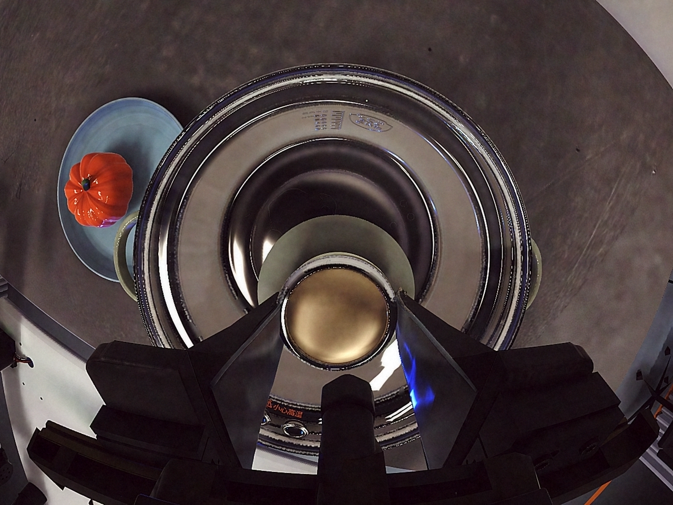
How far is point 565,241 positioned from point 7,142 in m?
0.795

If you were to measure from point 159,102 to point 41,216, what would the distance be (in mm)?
235

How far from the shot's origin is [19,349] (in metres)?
0.319

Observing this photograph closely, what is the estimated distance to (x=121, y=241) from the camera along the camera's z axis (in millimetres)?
186

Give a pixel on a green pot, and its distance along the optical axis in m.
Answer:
[133, 217], 0.181 m

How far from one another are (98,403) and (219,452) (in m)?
0.456

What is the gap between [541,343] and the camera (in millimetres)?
346

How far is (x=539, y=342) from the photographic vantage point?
0.346 metres

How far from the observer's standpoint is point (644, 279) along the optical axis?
1.119 ft

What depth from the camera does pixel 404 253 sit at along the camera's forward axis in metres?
0.138

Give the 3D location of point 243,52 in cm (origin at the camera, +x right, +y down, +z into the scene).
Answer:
(-9.6, -20.8, 27.4)

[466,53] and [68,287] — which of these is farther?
[68,287]

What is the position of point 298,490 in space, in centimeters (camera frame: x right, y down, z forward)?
(-0.6, 4.0, 4.3)

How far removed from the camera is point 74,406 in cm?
33.7

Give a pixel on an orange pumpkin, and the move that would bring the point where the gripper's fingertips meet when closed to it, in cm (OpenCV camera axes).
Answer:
[89, 194], offset (-23.9, -7.7, 10.6)

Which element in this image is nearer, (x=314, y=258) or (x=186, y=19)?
(x=314, y=258)

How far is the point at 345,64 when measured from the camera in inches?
5.79

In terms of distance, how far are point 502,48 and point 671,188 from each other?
0.405m

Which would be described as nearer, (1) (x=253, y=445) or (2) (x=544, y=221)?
(1) (x=253, y=445)
